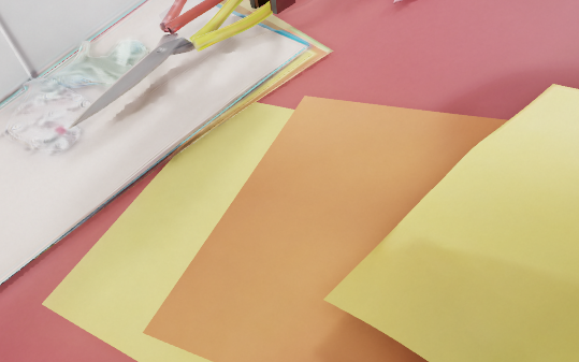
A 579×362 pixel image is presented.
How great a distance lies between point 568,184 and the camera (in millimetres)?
402

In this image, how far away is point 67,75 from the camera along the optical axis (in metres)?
0.61

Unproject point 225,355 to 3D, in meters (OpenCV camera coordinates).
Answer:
(-0.035, 0.093, 0.389)

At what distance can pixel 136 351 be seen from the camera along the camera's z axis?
1.330ft

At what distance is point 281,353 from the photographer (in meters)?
0.38

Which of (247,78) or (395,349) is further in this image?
(247,78)

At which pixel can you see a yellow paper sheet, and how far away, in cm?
(171, 216), 47.5 cm

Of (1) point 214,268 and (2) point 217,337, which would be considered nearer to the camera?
(2) point 217,337

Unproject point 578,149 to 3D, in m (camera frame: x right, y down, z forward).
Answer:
(0.157, -0.017, 0.419)

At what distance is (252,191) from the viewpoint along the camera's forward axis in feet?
1.54

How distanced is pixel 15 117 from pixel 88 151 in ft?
0.33

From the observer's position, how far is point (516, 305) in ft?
1.15

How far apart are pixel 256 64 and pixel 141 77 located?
9.0cm

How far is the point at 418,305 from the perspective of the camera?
14.06 inches

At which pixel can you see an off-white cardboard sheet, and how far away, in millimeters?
[32, 204], 514 millimeters

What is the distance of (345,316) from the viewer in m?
0.39

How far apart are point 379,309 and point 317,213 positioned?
0.321ft

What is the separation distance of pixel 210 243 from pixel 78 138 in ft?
0.57
